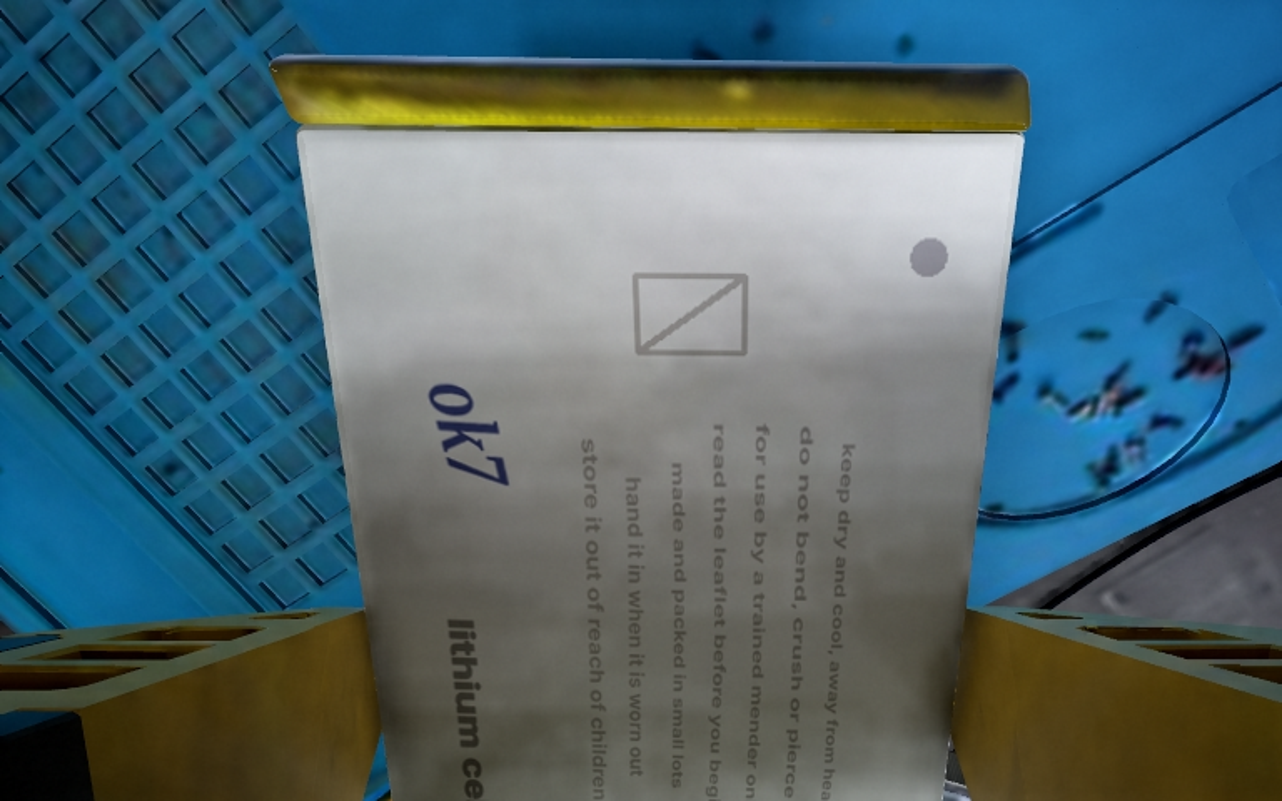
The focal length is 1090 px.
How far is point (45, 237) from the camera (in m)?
0.150
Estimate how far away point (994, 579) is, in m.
0.158
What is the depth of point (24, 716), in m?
0.061
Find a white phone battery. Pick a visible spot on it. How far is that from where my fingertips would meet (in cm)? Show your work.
Where the fingertips would meet: at (665, 659), depth ≈ 12.5 cm
White phone battery: at (575, 326), depth ≈ 10.2 cm
Forward = object depth - fingertip depth = 10.2 - 12.5 = -2.3 cm
Right of the fingertips ≈ -0.9 cm
Down from the fingertips ≈ -3.7 cm
Straight-line distance = √(forward² + right² + down²) = √((-2.3)² + (-0.9)² + (-3.7)²) = 4.4 cm
